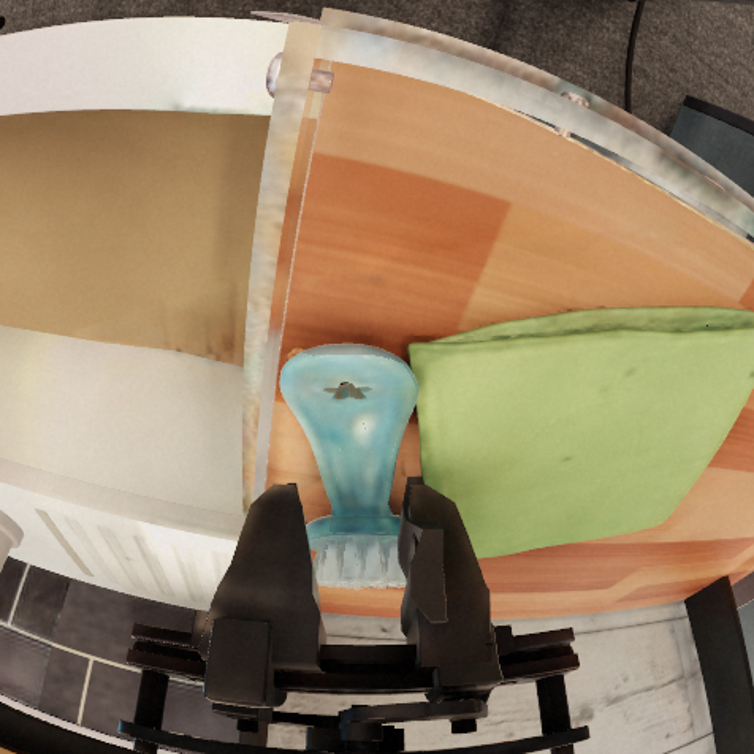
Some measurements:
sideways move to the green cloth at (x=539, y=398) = right by 0.042 m
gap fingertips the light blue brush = 0.025 m
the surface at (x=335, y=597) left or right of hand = left
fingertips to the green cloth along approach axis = 0.008 m
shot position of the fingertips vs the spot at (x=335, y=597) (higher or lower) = higher
